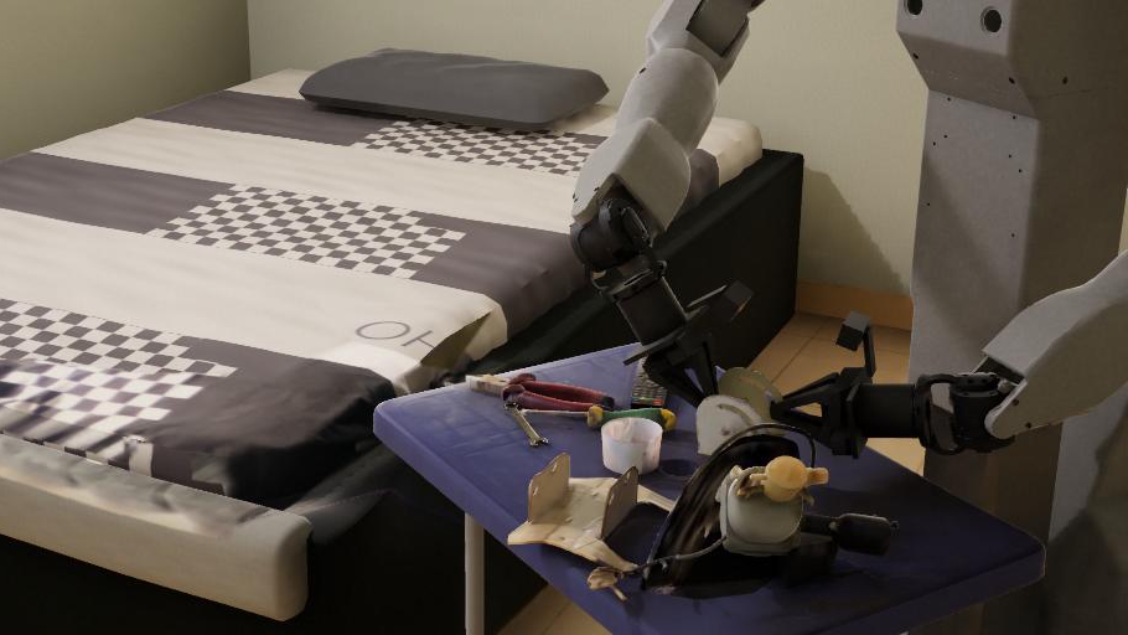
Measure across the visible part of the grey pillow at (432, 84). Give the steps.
True size ≈ 69.0 cm
Edges: (320, 70), (592, 105)
Size in pixels = √((592 - 320)² + (105 - 70)²) = 274 px
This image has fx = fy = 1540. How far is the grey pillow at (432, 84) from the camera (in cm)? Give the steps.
Distance = focal length × true size / size in pixels = 1540 × 69.0 / 274 = 387.8 cm
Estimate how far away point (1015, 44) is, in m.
1.644
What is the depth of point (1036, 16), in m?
1.647
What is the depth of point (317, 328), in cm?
249.2
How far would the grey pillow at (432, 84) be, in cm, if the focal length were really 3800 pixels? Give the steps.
Distance = focal length × true size / size in pixels = 3800 × 69.0 / 274 = 956.9 cm
